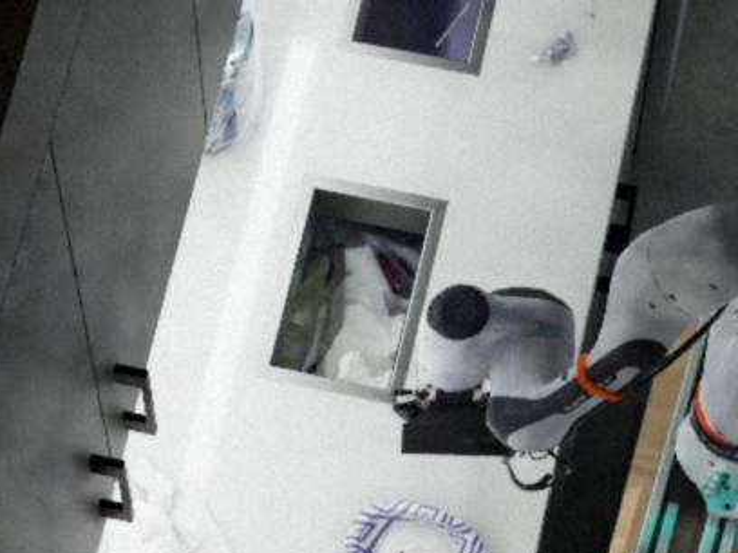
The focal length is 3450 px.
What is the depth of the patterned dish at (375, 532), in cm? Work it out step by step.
Actual span: about 17.1 cm
Opposite edges: (345, 547), (486, 552)
Span in the image = sqrt((486 - 345)^2 + (552 - 547)^2) = 141 px
Distance from the camera = focal length * actual span / span in the image = 3450 * 17.1 / 141 = 418.4 cm
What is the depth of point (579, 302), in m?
4.340
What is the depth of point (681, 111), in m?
5.377
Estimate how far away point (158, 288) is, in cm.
365.0
